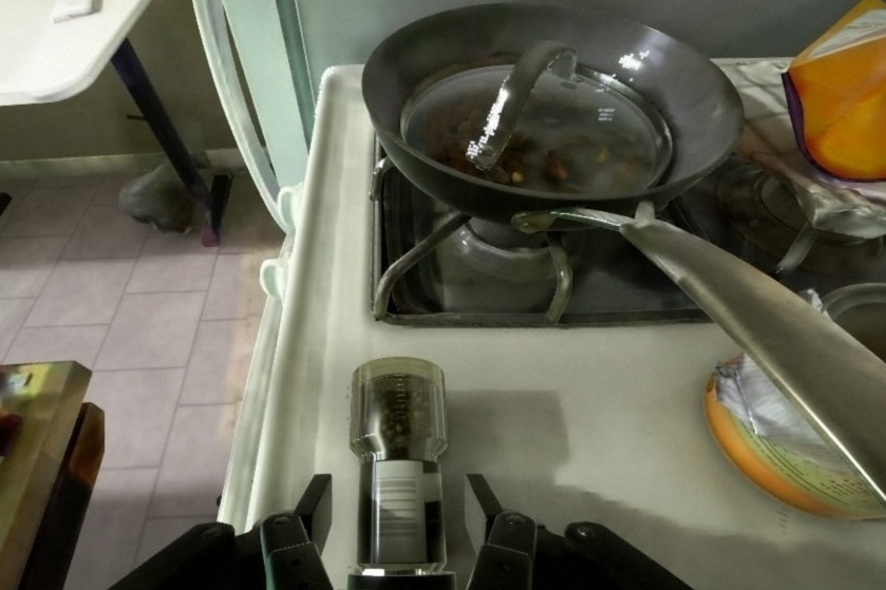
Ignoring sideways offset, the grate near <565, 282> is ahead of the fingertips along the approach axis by four centimetres.
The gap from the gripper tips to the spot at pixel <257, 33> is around forty-four centimetres.
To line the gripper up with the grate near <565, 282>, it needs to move nine centimetres right.
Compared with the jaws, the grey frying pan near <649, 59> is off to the right.
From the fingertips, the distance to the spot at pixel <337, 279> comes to fourteen centimetres.
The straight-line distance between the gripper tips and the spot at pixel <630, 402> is thirteen centimetres.
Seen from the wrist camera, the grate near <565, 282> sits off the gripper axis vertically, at ten centimetres up.
